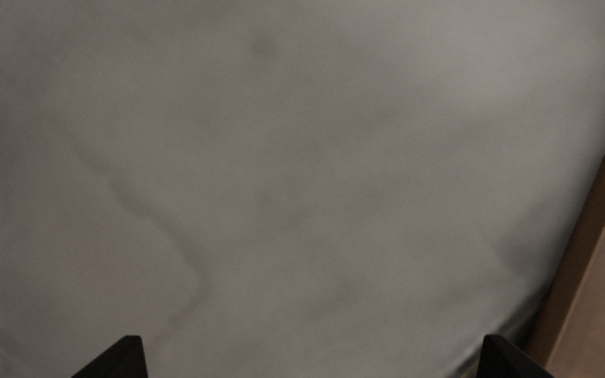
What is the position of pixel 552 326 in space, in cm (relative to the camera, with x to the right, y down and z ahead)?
(9.4, 5.1, 22.4)

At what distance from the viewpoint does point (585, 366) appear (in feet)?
0.752

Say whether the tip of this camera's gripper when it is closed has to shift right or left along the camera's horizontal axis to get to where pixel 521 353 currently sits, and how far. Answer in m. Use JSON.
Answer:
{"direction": "right", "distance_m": 0.035}

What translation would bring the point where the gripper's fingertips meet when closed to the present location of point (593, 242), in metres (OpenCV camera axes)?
(0.104, -0.013, 0.104)

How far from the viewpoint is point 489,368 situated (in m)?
0.104

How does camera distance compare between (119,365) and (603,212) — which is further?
(603,212)

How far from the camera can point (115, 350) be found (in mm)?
103

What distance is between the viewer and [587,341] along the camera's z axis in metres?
0.229

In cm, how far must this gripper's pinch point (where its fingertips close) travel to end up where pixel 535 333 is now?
15.4

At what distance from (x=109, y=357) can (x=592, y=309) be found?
192 mm

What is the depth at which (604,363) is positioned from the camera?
229 millimetres

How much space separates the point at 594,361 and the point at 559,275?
35 millimetres

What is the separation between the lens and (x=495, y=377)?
101 millimetres

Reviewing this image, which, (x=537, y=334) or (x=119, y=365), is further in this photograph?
(x=537, y=334)

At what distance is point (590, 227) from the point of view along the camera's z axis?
223mm

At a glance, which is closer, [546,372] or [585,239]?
[546,372]

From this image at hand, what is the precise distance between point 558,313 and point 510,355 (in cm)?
14.2

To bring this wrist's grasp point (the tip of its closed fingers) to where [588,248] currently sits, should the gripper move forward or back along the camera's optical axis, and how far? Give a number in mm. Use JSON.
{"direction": "forward", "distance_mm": 106}

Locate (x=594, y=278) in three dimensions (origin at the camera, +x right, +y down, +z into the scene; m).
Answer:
(0.111, 0.034, 0.227)

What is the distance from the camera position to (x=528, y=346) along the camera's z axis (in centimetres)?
23.6

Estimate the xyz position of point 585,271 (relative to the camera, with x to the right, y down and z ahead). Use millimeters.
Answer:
(102, 30, 215)

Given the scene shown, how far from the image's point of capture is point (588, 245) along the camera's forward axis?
22.0cm

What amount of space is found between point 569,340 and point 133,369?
18.2 cm
